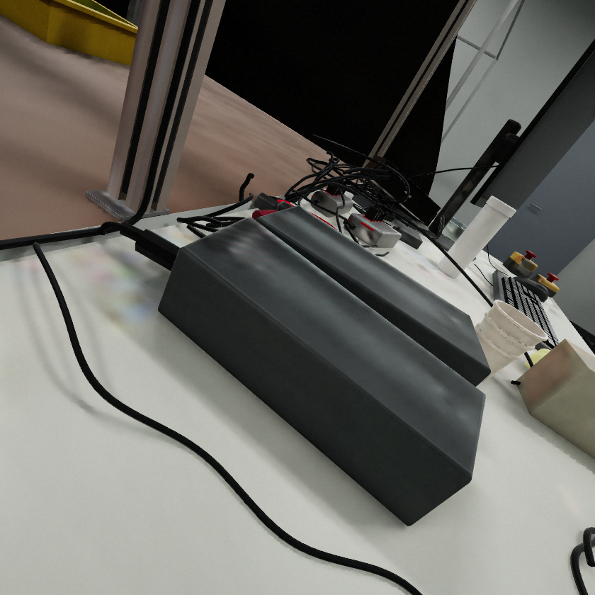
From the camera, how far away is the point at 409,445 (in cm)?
20.2

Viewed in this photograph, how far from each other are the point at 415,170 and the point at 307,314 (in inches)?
53.67

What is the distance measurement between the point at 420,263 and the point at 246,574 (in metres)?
0.70

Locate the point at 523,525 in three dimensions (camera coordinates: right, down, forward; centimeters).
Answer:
(16.8, 17.1, 27.0)

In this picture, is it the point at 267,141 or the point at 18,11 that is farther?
the point at 267,141

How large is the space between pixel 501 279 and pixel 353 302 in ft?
2.71

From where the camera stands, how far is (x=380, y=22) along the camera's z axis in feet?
4.27

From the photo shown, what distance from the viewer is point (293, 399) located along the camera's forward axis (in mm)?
229

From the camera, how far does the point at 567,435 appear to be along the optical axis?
16.76 inches

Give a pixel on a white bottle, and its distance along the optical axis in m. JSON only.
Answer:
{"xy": [498, 210], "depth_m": 0.725}

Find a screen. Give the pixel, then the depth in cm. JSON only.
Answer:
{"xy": [577, 93], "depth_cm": 79.4}

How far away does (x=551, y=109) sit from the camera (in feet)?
2.43

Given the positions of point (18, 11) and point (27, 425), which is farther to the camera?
point (18, 11)

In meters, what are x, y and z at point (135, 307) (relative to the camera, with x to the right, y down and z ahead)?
(-0.115, 0.008, 0.257)

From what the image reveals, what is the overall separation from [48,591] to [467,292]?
0.79 meters

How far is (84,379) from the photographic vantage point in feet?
0.63

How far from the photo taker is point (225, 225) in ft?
1.36

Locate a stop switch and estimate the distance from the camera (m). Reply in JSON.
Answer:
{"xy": [516, 259], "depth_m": 1.292}

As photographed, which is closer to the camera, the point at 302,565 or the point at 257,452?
the point at 302,565

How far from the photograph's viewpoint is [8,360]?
18.1 cm
